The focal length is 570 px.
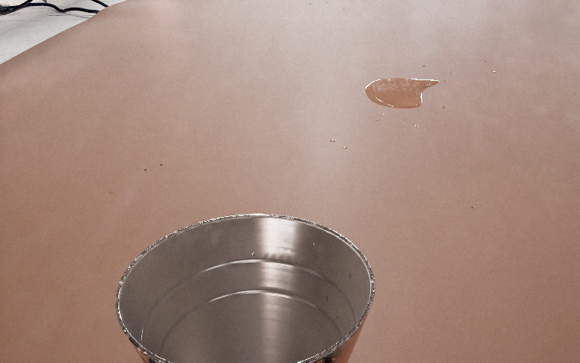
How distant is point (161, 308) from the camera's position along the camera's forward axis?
11.8 centimetres

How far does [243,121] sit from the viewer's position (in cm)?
49.7

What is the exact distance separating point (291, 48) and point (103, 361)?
0.533 meters

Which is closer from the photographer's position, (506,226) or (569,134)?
(506,226)

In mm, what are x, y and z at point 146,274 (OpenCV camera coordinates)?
(-29, 19, 115)

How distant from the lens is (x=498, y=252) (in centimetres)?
31.4

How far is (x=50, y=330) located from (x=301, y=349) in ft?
0.596

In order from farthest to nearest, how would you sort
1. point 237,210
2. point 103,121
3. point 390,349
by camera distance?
1. point 103,121
2. point 237,210
3. point 390,349

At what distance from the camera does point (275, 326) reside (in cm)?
13.2

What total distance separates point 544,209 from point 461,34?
1.508 feet

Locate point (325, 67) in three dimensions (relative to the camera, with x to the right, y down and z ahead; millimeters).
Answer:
(40, -126, 636)

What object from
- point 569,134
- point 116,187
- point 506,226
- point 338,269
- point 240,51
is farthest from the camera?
point 240,51

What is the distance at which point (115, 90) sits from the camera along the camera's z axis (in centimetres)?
58.2

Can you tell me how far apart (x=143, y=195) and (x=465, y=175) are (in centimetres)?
22.0

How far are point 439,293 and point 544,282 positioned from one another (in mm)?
55

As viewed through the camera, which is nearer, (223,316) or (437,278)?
(223,316)

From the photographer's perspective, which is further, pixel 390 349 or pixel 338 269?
pixel 390 349

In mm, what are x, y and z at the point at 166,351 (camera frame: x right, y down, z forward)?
(-25, 35, 117)

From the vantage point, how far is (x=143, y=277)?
0.114 meters

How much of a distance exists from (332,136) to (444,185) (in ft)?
0.367

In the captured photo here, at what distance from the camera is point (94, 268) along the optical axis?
0.310m

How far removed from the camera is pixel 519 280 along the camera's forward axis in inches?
11.48

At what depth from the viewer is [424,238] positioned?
12.91 inches
